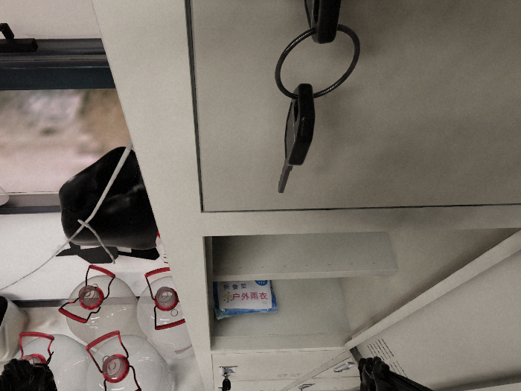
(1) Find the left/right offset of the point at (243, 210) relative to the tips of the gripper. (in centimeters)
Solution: The side-to-side move that centers the gripper on the point at (243, 210) is 1.9 cm to the right.
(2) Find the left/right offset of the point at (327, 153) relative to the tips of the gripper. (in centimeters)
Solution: The side-to-side move that centers the gripper on the point at (327, 153) is 5.9 cm to the right.
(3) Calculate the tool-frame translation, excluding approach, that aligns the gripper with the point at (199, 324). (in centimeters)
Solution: Aligning the claw with the point at (199, 324) in the gripper frame takes 2.2 cm to the left and 18.7 cm down.
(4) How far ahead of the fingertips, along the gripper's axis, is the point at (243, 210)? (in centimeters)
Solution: The fingertips would draw even with the point at (243, 210) after a forward move of 14.4 cm.
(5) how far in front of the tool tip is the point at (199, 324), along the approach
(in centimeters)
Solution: Ignoring sideways offset, the point at (199, 324) is ahead of the fingertips along the gripper's axis by 32.7 cm.
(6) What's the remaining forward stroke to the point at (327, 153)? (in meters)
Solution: For the fingertips to be even with the point at (327, 153), the arm must advance 0.108 m.
